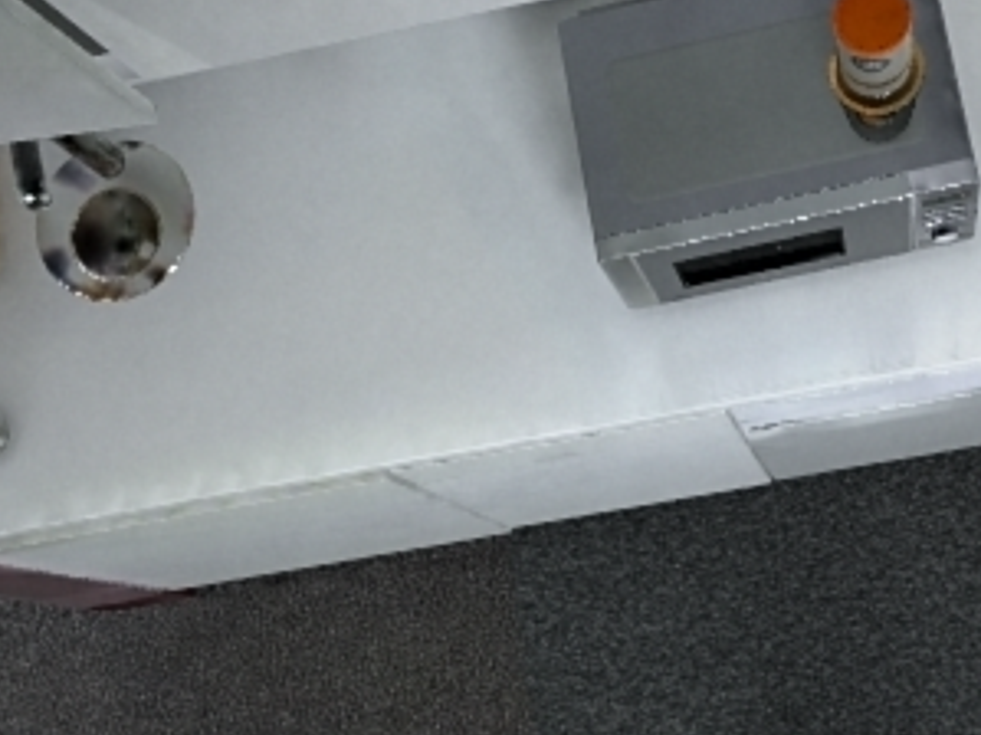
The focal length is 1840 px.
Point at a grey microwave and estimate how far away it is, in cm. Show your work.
Location: (749, 132)
Opposite edges: (581, 164), (957, 84)
Size in pixels = sqrt((957 - 581)^2 + (164 - 84)^2) = 384 px
Actual size ≈ 43.2 cm
Distance from the camera = focal length * actual size / size in pixels = 1840 * 43.2 / 384 = 207.0 cm
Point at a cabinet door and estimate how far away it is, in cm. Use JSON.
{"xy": [424, 523], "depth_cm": 284.5}
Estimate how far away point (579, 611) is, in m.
3.194
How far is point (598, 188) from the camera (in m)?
2.092
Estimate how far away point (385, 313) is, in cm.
237.6
